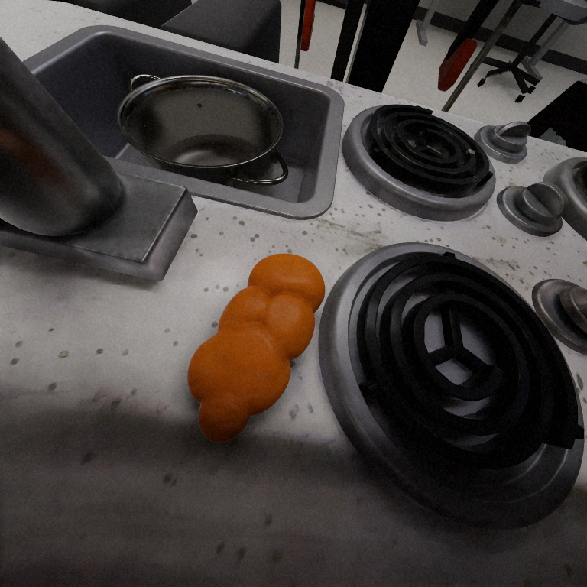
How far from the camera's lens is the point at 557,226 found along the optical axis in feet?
0.52

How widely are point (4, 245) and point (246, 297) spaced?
12.6 cm

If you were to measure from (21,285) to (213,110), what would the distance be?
22.9 centimetres

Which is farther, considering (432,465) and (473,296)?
(473,296)

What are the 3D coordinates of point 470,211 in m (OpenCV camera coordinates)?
(0.135, -0.063, 0.148)

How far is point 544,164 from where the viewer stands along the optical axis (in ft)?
0.68

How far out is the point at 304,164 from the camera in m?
0.26

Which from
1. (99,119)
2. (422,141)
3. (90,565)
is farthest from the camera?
(99,119)

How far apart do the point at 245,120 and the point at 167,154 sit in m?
0.09

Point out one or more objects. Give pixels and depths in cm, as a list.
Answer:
- silver metal pot (199, 128): 21.8 cm
- hob knob (517, 132): 19.4 cm
- orange lumpy toy (222, 369): 6.9 cm

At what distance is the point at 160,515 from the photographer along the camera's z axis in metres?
0.07

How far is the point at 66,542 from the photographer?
2.49 inches

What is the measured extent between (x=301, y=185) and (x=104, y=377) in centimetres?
24.6

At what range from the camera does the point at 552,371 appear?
9.6 centimetres

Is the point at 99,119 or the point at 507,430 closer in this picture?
the point at 507,430

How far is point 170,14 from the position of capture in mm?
1012

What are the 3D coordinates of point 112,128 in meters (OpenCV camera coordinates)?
(-0.192, -0.175, 0.207)

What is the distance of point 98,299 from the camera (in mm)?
93
